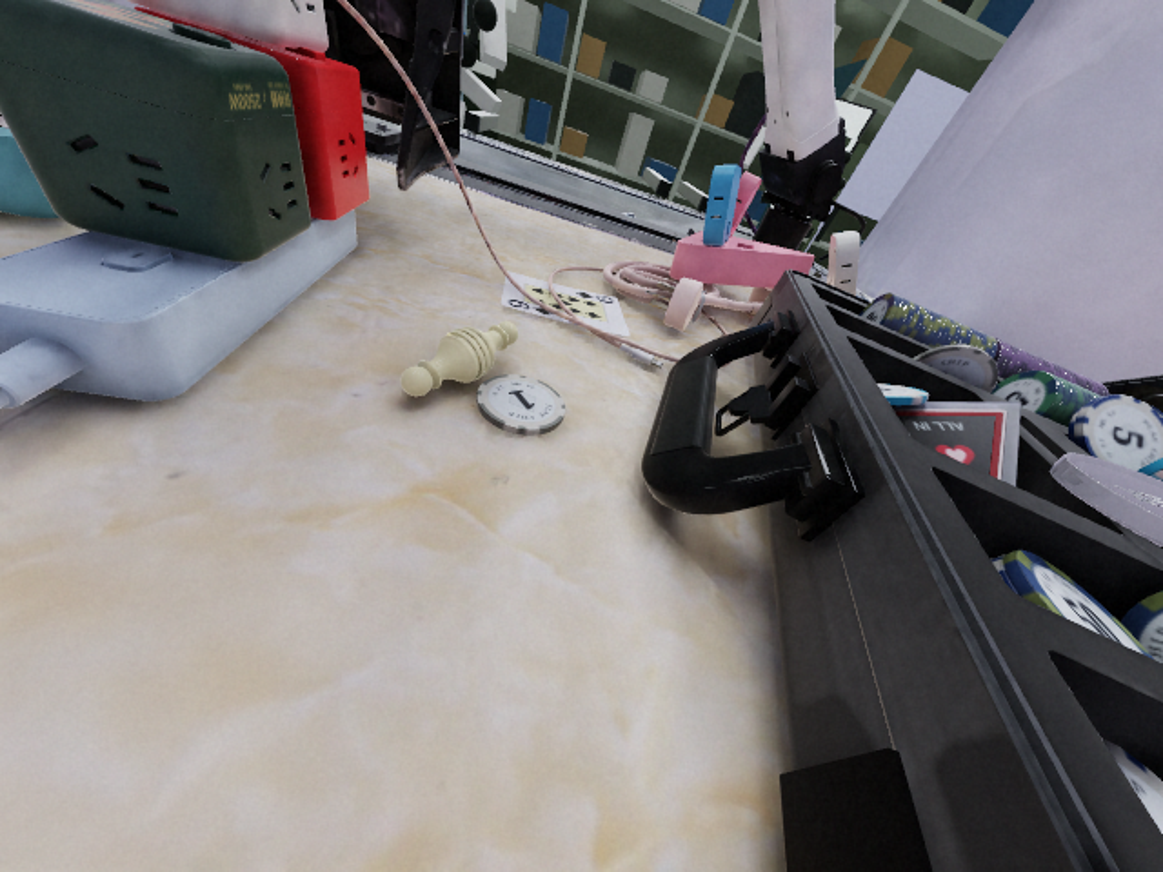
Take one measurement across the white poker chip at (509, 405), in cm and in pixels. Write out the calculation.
Physical size ≈ 4.0 cm
Endpoints: (476, 405), (565, 405)
Apparent size = 565 - 476 = 89 px
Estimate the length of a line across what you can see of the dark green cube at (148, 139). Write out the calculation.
Physical size ≈ 6.6 cm
Endpoints: (127, 239), (174, 23)
Apparent size = sqrt((174 - 127)^2 + (239 - 23)^2) = 221 px
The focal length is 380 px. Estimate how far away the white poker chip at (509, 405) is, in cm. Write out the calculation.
Distance = focal length * physical size / apparent size = 380 * 4.0 / 89 = 17.1 cm
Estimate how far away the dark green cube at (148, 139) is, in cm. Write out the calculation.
Distance = focal length * physical size / apparent size = 380 * 6.6 / 221 = 11.3 cm
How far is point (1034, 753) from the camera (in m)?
0.049
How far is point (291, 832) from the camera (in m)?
0.065
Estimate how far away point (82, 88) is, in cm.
10.3
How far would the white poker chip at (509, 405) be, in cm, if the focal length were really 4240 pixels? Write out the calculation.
Distance = focal length * physical size / apparent size = 4240 * 4.0 / 89 = 190.6 cm
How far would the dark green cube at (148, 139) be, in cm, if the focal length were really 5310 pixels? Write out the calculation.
Distance = focal length * physical size / apparent size = 5310 * 6.6 / 221 = 158.6 cm
